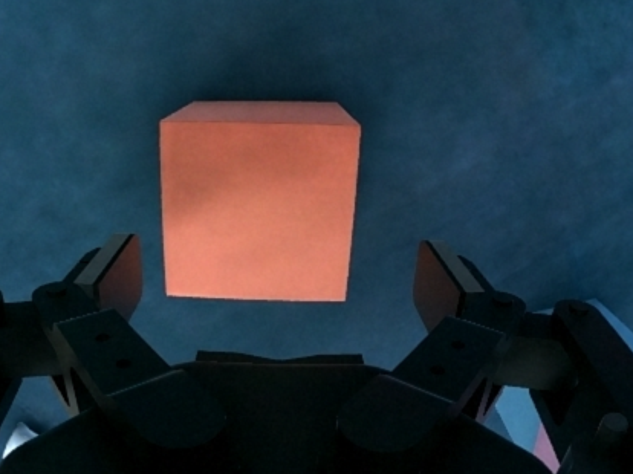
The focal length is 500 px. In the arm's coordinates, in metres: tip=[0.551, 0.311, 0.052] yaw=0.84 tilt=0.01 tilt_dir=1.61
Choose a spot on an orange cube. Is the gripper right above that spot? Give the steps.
Orange cube: at (288, 237)
Spot straight below the gripper: (278, 226)
Offset right in the picture: about 0.004 m
Offset up in the picture: about -0.004 m
Picture right, in the arm's axes = (cos(yaw), sin(yaw)) = (cos(0.84), sin(0.84)) = (0.667, 0.745)
Picture up, in the arm's axes = (-sin(yaw), cos(yaw)) = (-0.745, 0.667)
Move = offset right * picture right + offset up * picture up = 0.004 * (0.667, 0.745) + (-0.004) * (-0.745, 0.667) = (0.006, 0.000) m
Goal = tip + move = (0.551, 0.311) + (0.006, 0.000) = (0.557, 0.311) m
Length of the move = sqrt(0.006^2 + 0.000^2) = 0.006 m
Lined up (within 0.02 m)? 0.006 < 0.02, so yes
